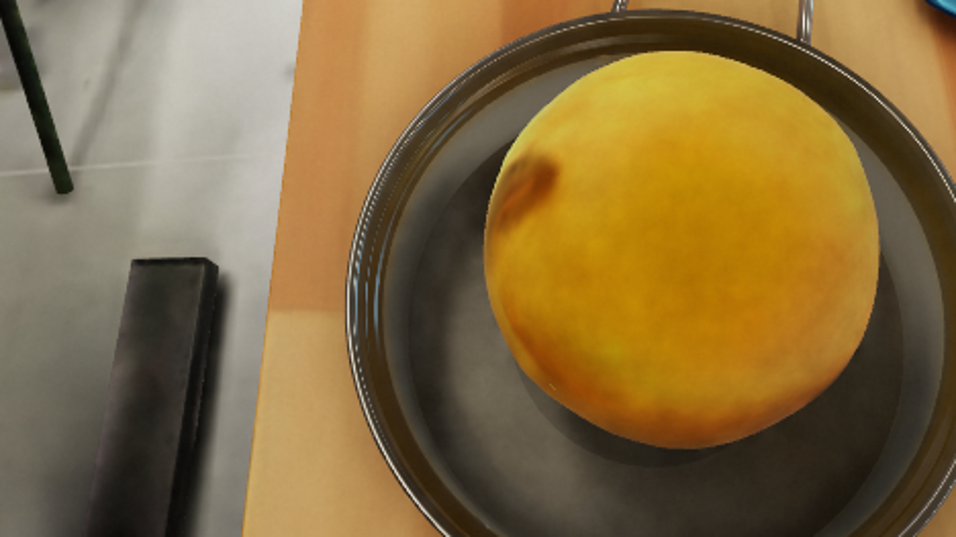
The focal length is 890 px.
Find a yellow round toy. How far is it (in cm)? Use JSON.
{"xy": [734, 227], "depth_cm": 11.1}
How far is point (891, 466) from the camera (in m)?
0.141
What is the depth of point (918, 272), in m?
0.150
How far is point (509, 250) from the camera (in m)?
0.123
